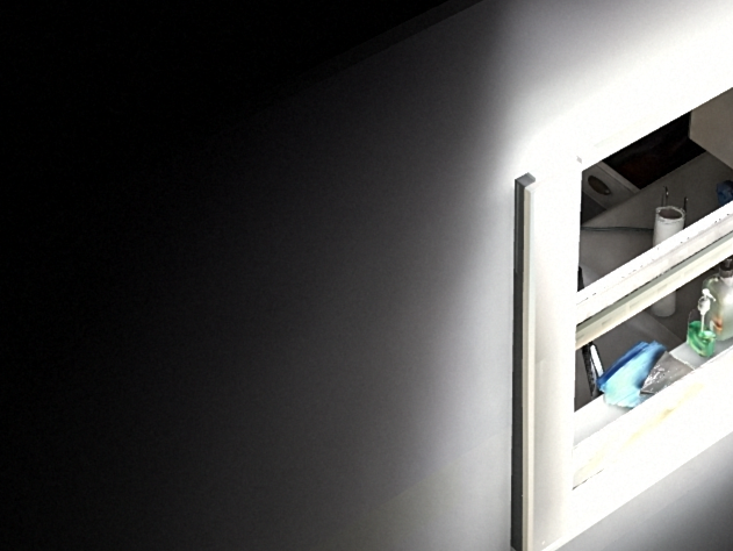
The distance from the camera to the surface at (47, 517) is 2.9 metres.
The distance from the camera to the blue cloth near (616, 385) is 4.1 metres.
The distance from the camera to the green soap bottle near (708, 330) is 4.1 metres.
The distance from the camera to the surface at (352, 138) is 2.9 metres.
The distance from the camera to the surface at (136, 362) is 2.9 metres.
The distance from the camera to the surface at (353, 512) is 3.4 metres.
